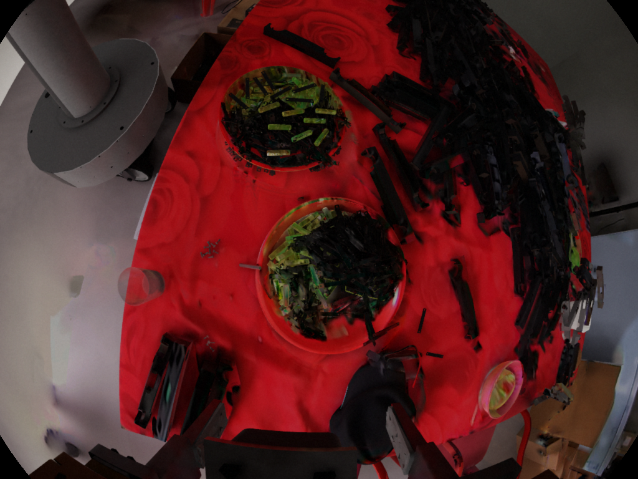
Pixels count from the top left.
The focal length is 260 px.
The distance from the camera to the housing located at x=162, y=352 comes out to 339mm.
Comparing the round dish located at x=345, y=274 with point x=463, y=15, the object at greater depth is point x=463, y=15.
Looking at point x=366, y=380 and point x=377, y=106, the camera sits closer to point x=366, y=380.
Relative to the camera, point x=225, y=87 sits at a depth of 436mm.
